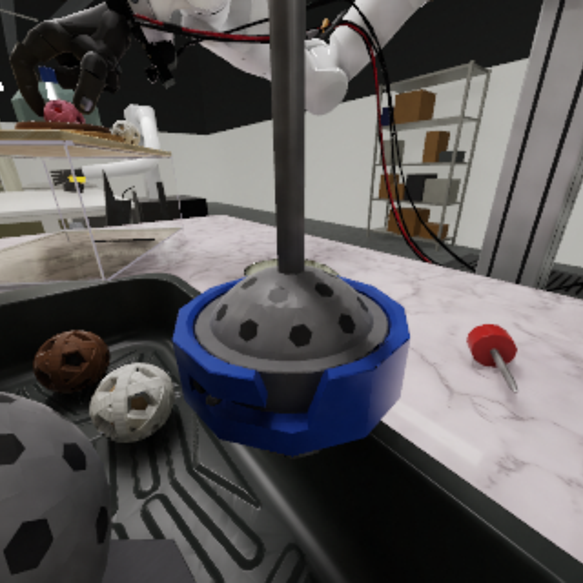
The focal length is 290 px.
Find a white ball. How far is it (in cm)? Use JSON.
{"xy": [137, 416], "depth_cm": 14.8}
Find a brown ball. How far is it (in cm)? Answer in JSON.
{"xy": [82, 365], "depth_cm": 19.0}
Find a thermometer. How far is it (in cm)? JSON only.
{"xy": [490, 345], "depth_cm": 22.0}
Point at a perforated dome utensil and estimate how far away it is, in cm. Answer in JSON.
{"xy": [319, 332], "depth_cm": 6.2}
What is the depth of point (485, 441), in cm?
16.6
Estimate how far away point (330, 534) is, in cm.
12.1
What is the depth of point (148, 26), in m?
0.354
